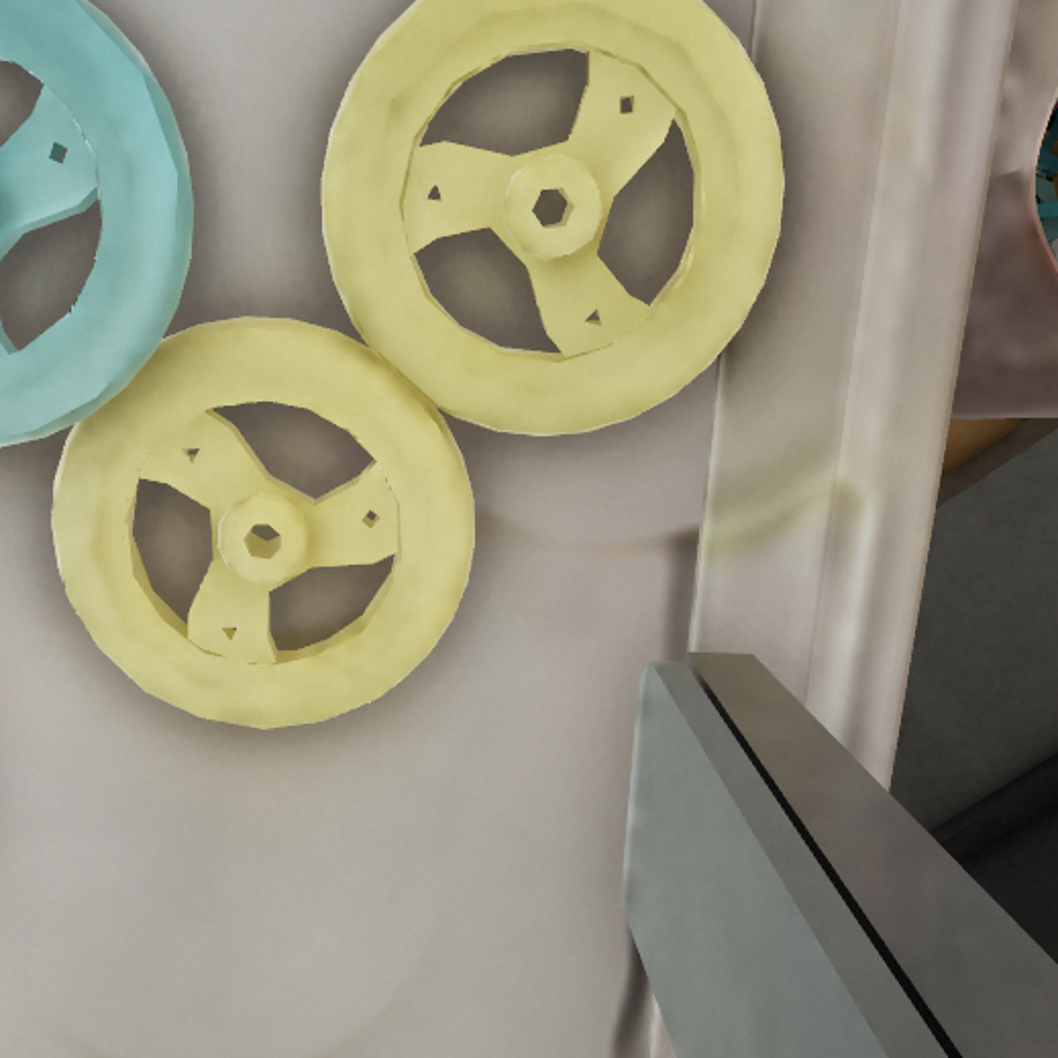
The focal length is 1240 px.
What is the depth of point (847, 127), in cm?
8.4
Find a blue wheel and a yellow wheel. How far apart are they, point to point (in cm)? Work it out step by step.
Blue wheel: pixel (119, 312), depth ≈ 7.9 cm
Yellow wheel: pixel (349, 663), depth ≈ 9.3 cm
Offset across the image ≈ 2.7 cm
Depth offset = 9.3 − 7.9 = 1.4 cm
Total distance = √(offset across the image² + depth offset²) = √(2.7² + 1.4²) = 3.0 cm
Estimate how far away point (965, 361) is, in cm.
25.5
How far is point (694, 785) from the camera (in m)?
0.062
